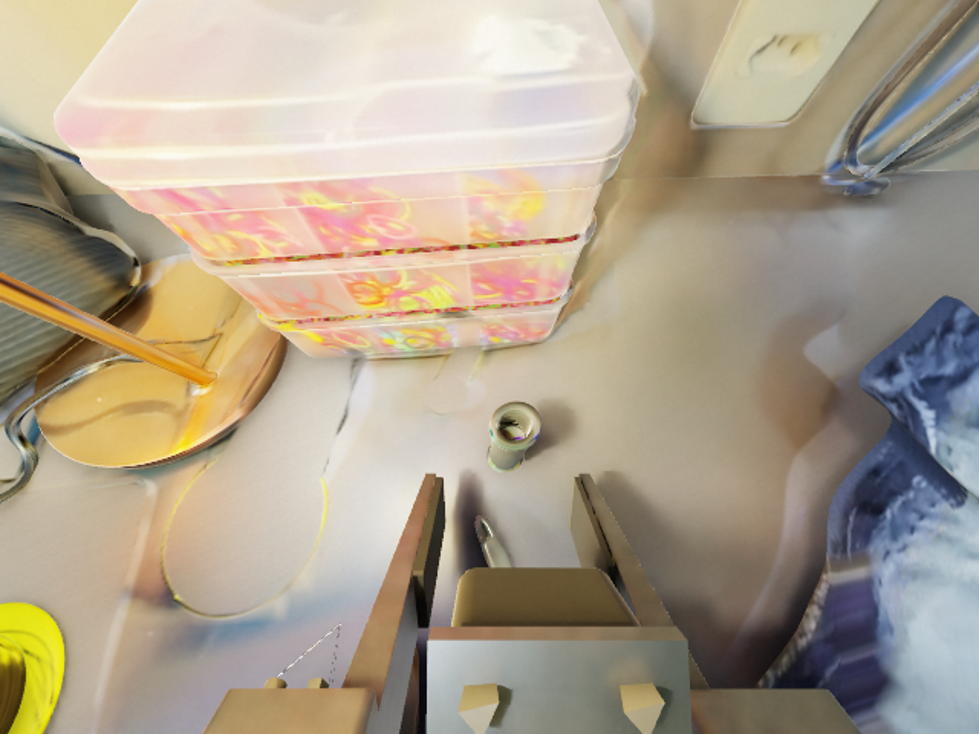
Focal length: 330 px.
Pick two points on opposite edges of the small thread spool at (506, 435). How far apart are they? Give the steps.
Real size: about 1.8 cm
Opposite edges: (489, 434), (536, 439)
Apparent size = sqrt((536 - 489)^2 + (439 - 434)^2) = 47 px
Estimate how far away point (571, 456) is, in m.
0.173
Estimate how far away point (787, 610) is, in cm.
14.6
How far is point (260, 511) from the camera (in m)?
0.162
